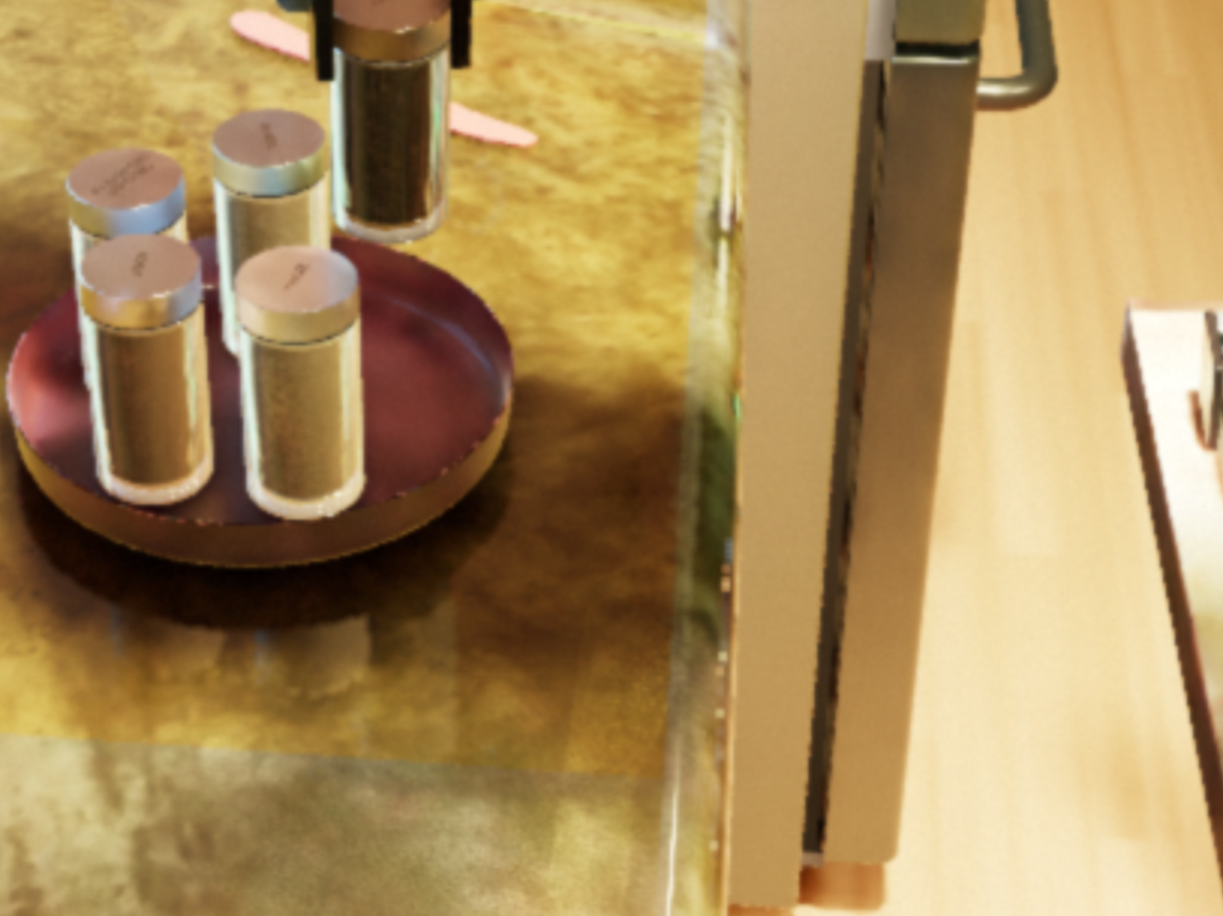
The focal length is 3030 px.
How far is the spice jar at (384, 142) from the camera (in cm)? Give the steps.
Physical size ≈ 4.2 cm
Edge pixels: (330, 142), (449, 142)
Size in pixels = 449 − 330 = 119 px
Depth = focal length × physical size / size in pixels = 3030 × 4.2 / 119 = 106.9 cm
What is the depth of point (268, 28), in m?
1.393
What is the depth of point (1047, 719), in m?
2.338
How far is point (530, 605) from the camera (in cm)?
105.8
